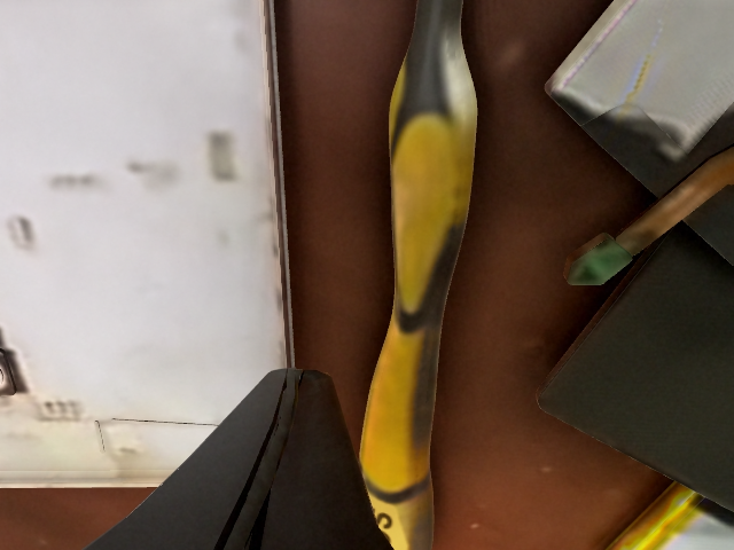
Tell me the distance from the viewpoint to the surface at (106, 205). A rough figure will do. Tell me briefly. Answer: Looks like 12 cm.
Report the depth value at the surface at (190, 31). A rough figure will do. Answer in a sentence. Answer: That's 10 cm.
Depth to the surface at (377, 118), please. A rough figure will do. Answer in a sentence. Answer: That's 11 cm.
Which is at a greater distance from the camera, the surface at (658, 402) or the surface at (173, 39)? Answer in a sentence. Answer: The surface at (658, 402) is more distant.
